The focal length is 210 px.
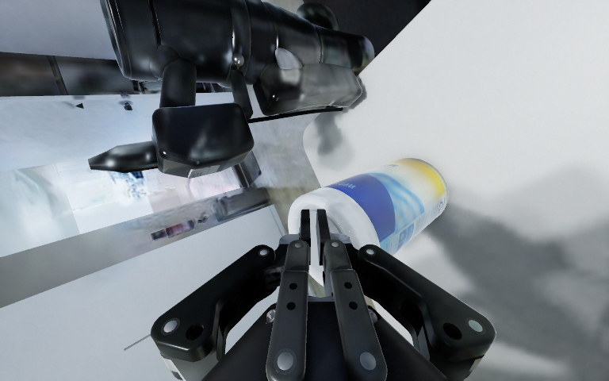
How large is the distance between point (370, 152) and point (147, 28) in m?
0.332

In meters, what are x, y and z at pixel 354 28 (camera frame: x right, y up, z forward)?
(0.283, 0.908, 1.202)

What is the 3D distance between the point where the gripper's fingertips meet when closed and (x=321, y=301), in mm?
77

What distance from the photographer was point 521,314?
282 millimetres

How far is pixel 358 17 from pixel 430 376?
1516mm

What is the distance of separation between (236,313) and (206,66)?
23.6cm

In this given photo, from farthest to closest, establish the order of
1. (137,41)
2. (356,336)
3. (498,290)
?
(498,290)
(137,41)
(356,336)

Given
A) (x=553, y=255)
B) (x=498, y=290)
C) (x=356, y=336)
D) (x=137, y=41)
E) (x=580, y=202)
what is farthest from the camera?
(x=498, y=290)

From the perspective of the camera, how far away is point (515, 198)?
0.837ft

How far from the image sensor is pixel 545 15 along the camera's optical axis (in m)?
0.203

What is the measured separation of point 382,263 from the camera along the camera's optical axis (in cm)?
10.6

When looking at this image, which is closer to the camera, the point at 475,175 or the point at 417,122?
the point at 475,175

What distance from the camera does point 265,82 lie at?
0.260 meters

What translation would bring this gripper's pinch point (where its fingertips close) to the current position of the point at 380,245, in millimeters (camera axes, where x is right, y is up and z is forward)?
(63, -29, 34)

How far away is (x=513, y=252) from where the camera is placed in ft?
0.886

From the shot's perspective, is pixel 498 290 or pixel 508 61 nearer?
pixel 508 61

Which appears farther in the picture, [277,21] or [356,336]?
[277,21]

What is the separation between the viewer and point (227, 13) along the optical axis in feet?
0.698

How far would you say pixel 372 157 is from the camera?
386 millimetres

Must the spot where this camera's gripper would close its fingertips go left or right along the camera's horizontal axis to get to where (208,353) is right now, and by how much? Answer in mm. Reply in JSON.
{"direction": "left", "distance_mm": 42}

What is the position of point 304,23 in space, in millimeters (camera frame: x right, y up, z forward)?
(1, 213, 273)

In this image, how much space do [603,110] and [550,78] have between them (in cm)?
5.0

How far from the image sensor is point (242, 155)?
0.208m

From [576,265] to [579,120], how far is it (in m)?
0.154

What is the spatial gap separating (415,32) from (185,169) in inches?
13.03

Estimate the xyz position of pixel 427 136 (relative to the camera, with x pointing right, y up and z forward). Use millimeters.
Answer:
(177, 78, 309)

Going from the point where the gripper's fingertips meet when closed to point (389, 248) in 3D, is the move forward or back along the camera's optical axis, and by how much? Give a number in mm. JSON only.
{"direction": "forward", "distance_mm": 48}
